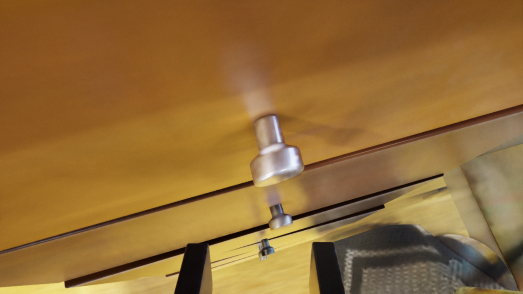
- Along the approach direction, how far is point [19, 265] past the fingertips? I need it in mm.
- About 42 mm, forward only.
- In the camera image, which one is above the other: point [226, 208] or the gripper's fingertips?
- In the camera image, point [226, 208] is above the gripper's fingertips.
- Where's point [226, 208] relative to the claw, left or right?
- Left, judging by the image.
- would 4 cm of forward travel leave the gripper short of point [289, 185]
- yes
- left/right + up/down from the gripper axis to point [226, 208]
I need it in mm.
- You'd move 18 mm left and 22 mm down.
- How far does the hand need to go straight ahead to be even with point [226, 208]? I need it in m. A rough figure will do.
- 0.06 m from the fingertips.
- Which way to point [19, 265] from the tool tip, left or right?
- I'm going with left.
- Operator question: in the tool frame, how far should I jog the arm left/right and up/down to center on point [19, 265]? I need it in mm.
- Move 120 mm left and 41 mm down.
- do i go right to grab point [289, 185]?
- yes
